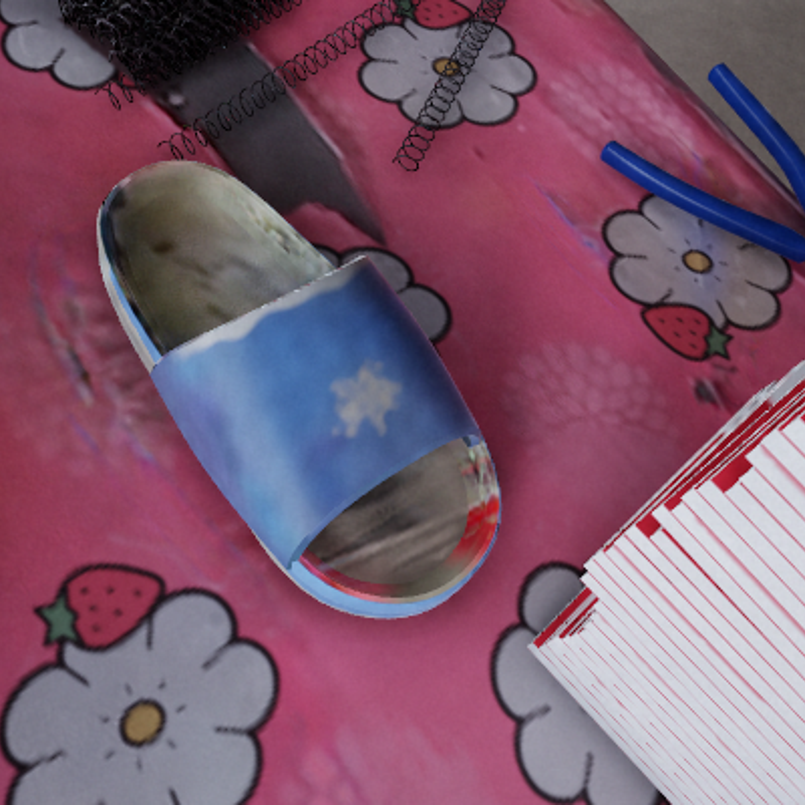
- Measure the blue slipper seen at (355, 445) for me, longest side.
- ~17.9cm
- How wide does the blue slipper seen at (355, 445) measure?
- ~7.7cm
